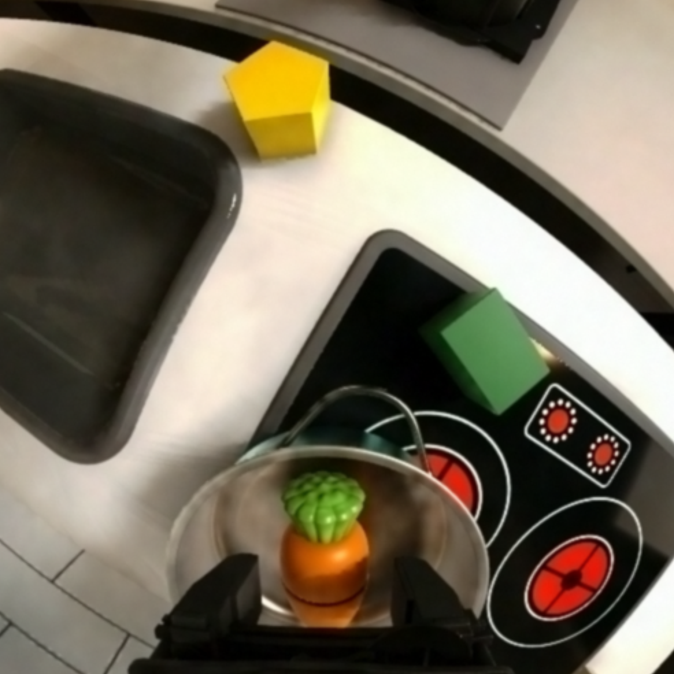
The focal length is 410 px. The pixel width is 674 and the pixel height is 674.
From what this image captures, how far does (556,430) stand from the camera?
17.1cm

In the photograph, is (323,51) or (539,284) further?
(323,51)

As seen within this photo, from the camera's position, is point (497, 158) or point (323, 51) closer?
point (323, 51)

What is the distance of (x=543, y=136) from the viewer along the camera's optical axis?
28.9cm

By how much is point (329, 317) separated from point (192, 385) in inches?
2.71

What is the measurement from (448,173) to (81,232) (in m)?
0.225

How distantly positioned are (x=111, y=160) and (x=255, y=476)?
22.0cm

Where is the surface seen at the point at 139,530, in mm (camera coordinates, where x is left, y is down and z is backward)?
(105, 98, -178)

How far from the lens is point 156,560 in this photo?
17.8 cm

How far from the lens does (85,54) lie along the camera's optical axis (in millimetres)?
168

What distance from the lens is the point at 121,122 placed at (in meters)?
0.171

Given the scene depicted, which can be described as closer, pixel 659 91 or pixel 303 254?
pixel 303 254

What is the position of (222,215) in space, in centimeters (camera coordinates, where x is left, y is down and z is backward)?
(4.9, -5.3, -16.7)

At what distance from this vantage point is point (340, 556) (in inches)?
5.18

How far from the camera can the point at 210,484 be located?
0.120 metres

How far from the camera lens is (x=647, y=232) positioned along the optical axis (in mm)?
291

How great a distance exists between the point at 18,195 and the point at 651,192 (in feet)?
1.744
